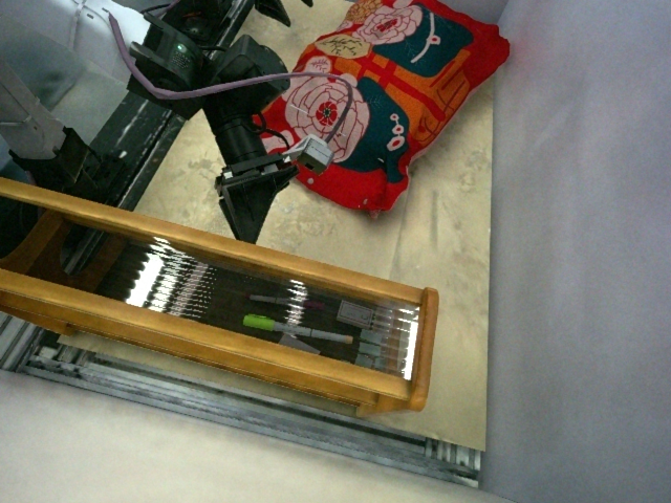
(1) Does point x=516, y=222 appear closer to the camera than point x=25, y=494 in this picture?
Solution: No
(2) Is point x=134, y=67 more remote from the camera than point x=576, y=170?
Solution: No
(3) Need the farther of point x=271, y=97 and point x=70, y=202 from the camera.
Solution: Point x=271, y=97
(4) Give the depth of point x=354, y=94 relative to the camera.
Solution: 736 mm
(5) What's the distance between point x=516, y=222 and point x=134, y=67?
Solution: 614 mm
